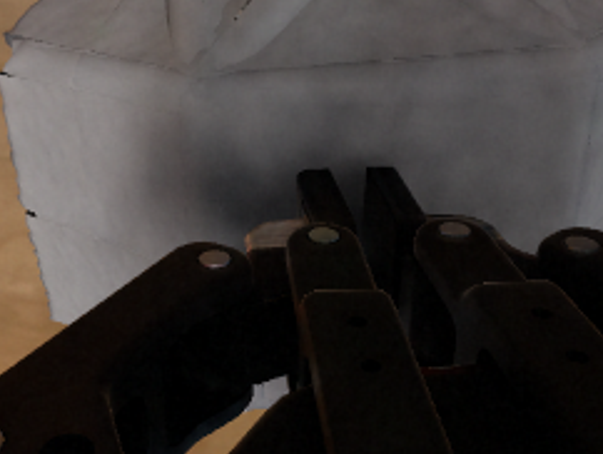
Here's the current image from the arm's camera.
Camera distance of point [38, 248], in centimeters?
20.5 cm.
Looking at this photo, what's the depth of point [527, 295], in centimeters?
10.7 cm.
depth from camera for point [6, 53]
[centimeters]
29.8 cm.
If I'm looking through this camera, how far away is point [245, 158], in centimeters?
15.5 cm.
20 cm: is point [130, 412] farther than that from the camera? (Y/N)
N.
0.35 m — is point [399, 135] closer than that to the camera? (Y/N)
Y.
